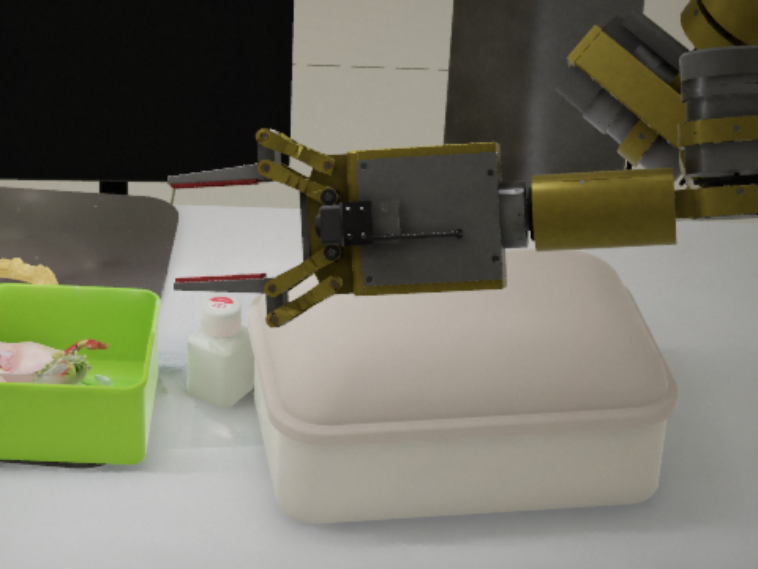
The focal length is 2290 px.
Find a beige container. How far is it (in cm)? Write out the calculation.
Location: (600, 454)
Edges: (262, 439), (651, 496)
Size in pixels = √((651 − 262)² + (496 − 439)²) = 393 px
Actual size ≈ 27.9 cm
Depth = focal length × actual size / size in pixels = 2290 × 27.9 / 393 = 162.6 cm
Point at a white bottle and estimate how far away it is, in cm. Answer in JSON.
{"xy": [213, 384], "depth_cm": 171.0}
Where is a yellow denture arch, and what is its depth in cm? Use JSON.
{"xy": [21, 271], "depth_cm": 186.0}
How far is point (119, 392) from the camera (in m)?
1.612
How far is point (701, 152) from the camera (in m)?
1.392
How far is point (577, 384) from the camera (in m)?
1.568
